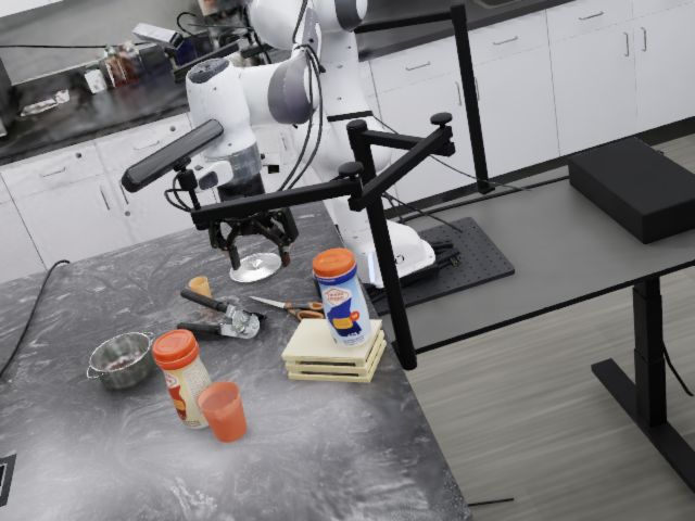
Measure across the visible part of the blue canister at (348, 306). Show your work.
Real size: about 7.4 cm
Endpoints: (324, 312), (365, 302)
Size in the image = sqrt((365 - 324)^2 + (312 - 302)^2) = 42 px
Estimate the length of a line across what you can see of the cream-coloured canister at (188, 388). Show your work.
Real size: about 7.4 cm
Endpoints: (170, 396), (210, 380)
Size in the image = sqrt((210 - 170)^2 + (396 - 380)^2) = 43 px
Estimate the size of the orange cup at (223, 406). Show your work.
Real size: about 10.4 cm
Endpoints: (212, 384), (239, 438)
Size in the image = sqrt((239 - 212)^2 + (438 - 384)^2) = 60 px
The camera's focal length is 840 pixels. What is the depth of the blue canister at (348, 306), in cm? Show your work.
Distance = focal length * real size / size in the image = 840 * 7.4 / 42 = 148.0 cm
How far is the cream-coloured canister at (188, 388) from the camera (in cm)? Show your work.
Distance = focal length * real size / size in the image = 840 * 7.4 / 43 = 144.6 cm
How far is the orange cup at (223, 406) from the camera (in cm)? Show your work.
Distance = focal length * real size / size in the image = 840 * 10.4 / 60 = 145.6 cm
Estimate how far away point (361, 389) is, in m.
1.48
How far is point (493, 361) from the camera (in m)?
2.98
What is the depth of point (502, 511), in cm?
241.4
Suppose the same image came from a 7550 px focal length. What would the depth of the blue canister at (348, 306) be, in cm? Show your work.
Distance = focal length * real size / size in the image = 7550 * 7.4 / 42 = 1330.2 cm
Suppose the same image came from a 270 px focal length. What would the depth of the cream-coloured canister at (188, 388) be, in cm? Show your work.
Distance = focal length * real size / size in the image = 270 * 7.4 / 43 = 46.5 cm
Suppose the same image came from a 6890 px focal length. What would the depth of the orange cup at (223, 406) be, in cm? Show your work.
Distance = focal length * real size / size in the image = 6890 * 10.4 / 60 = 1194.3 cm
